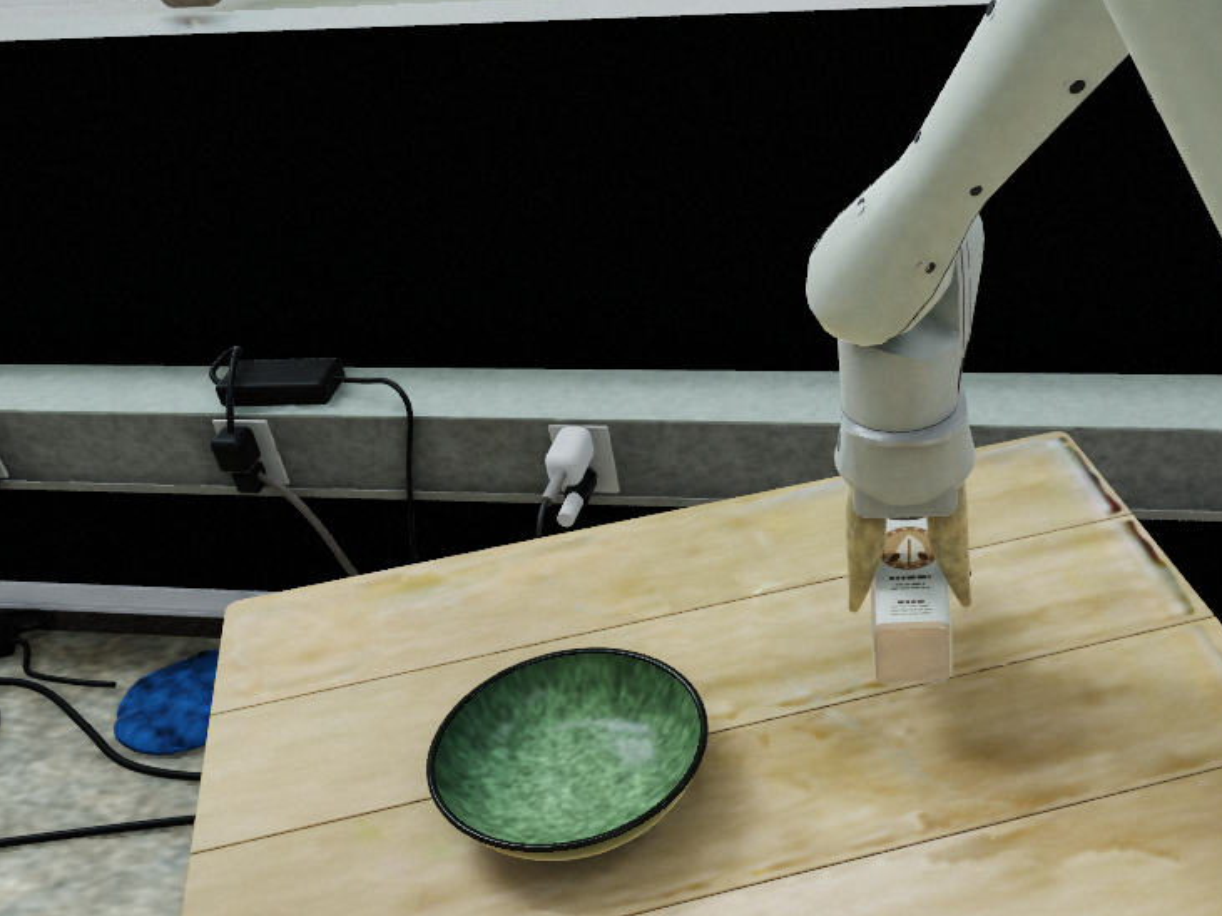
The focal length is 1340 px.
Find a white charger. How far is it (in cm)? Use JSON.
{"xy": [567, 462], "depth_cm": 142.0}
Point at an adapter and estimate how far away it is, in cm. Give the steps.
Pixel: (295, 376)
Edge pixels: (235, 383), (332, 381)
Size in the image = √((332 − 235)² + (383 − 381)²) = 97 px
Real size ≈ 11.0 cm
Depth = focal length × real size / size in the image = 1340 × 11.0 / 97 = 152.0 cm
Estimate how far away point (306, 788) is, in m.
1.011
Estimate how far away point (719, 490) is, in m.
1.505
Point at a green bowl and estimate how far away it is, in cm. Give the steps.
Pixel: (569, 748)
Edge pixels: (433, 800), (705, 709)
Size in the image = √((705 − 433)² + (800 − 709)²) = 287 px
Real size ≈ 20.0 cm
Depth = focal length × real size / size in the image = 1340 × 20.0 / 287 = 93.4 cm
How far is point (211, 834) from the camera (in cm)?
98.0
